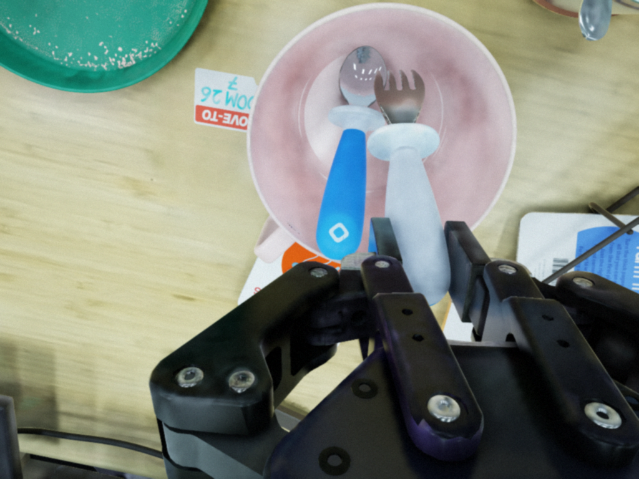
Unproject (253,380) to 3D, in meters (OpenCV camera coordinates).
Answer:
(-0.012, 0.026, 0.081)

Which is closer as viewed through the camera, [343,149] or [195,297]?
[343,149]

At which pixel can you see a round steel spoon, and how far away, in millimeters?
(593, 27), 158 millimeters

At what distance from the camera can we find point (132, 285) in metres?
0.358

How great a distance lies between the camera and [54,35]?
0.889ft

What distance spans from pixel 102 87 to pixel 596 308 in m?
0.280

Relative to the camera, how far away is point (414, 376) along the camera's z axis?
77mm

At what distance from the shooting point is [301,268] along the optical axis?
0.121 meters

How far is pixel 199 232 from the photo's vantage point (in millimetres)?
332

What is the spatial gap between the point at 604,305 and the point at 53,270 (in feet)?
1.251

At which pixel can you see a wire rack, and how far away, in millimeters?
[568, 267], 266 millimeters

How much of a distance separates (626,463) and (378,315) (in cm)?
4.9

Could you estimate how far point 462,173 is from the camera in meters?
0.257

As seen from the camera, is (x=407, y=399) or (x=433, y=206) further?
(x=433, y=206)

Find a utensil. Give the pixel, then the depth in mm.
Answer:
(424, 244), 156 mm

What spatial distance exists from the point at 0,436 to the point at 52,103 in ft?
0.889

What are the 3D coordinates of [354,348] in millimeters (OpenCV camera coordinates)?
(30, 93, 372)

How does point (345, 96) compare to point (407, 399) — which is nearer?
point (407, 399)

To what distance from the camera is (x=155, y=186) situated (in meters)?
0.317

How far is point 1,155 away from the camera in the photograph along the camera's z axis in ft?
1.033
